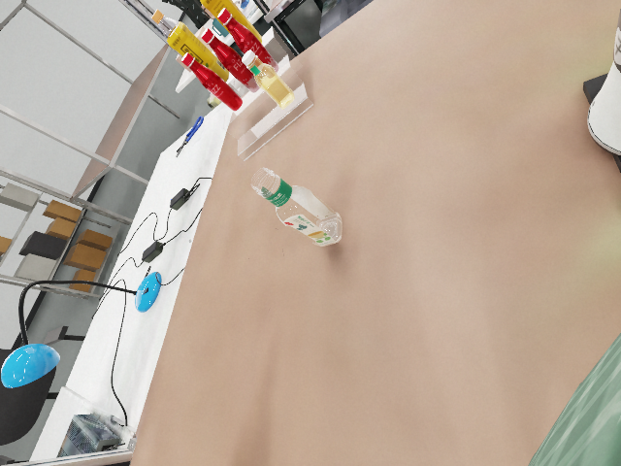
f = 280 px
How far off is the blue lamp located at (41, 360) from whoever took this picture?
73.9 centimetres
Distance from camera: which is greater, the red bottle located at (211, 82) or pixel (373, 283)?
The red bottle located at (211, 82)
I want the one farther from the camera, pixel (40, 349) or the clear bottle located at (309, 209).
Pixel (40, 349)
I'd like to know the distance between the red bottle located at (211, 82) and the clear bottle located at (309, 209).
59.1 centimetres
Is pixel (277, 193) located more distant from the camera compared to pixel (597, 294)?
Yes
